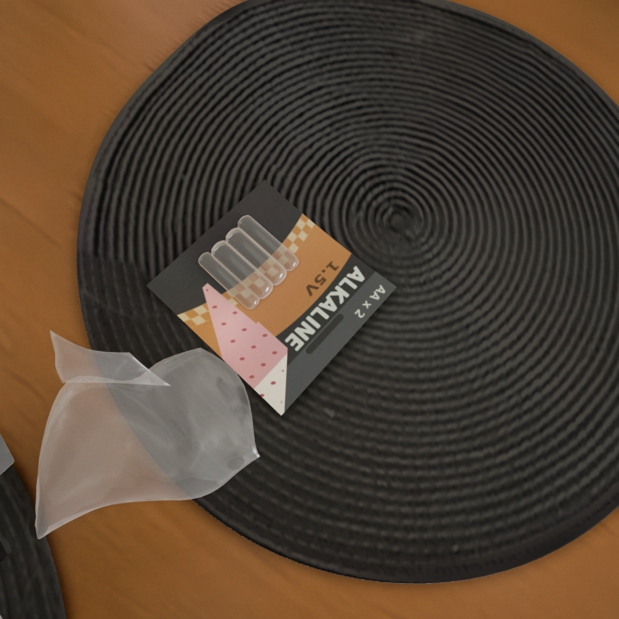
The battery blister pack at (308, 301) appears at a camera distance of 22 cm.
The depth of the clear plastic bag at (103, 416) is 19 cm.
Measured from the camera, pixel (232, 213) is 23 cm away.
